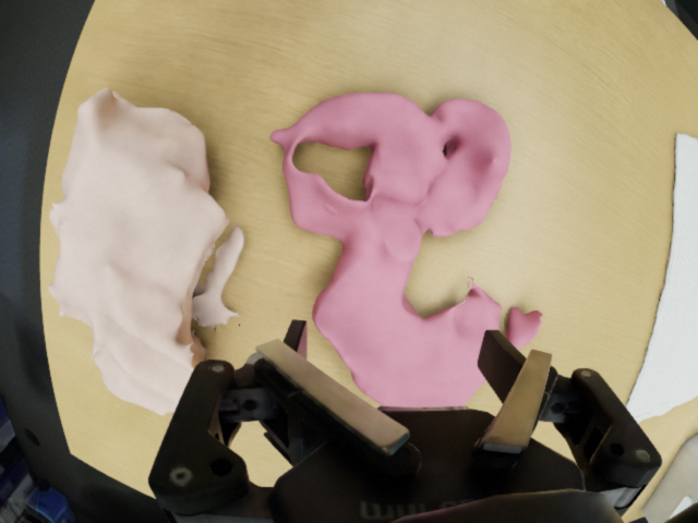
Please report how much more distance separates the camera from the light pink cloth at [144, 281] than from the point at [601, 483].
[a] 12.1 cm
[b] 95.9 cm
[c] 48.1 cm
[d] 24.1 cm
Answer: a
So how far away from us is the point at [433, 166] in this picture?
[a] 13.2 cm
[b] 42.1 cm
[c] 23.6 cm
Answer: c
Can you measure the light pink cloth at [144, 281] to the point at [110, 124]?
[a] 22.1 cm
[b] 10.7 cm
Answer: b
